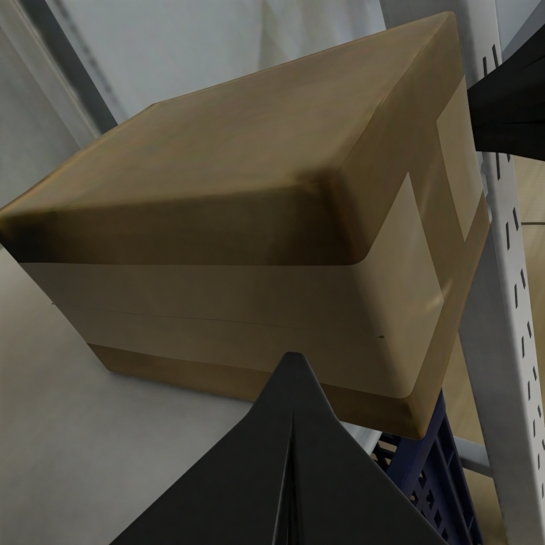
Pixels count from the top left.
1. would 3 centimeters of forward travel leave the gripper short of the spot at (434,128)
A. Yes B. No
A.
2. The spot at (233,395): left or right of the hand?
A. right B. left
B.
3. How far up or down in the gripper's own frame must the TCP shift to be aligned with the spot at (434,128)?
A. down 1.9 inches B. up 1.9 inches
B.
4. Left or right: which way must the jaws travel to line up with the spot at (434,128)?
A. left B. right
B.
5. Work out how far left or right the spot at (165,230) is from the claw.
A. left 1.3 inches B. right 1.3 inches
A.
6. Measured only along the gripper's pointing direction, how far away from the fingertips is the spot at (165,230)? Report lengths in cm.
1.9 centimeters.
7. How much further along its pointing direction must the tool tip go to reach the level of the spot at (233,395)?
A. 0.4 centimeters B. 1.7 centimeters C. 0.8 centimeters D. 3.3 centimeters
D.
